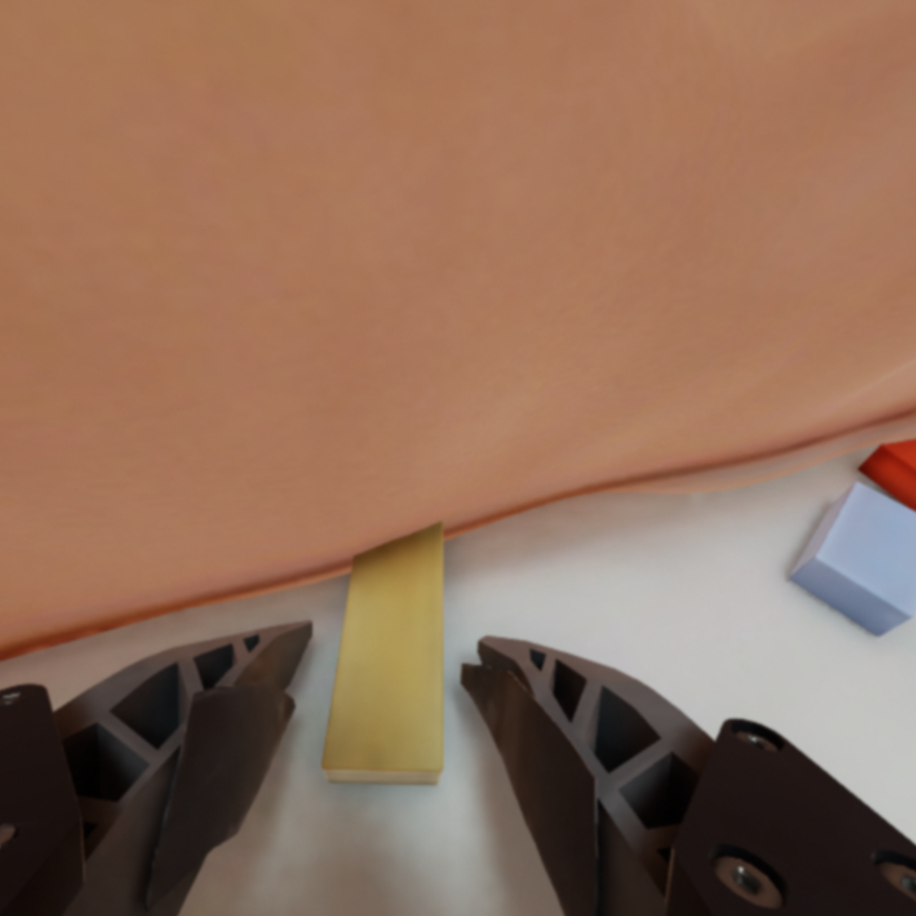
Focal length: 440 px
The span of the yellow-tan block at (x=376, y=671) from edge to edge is 28 millimetres.
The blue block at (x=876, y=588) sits 141 millimetres from the camera.
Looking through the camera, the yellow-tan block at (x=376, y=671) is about 116 millimetres away.
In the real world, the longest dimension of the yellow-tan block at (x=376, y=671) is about 63 millimetres.
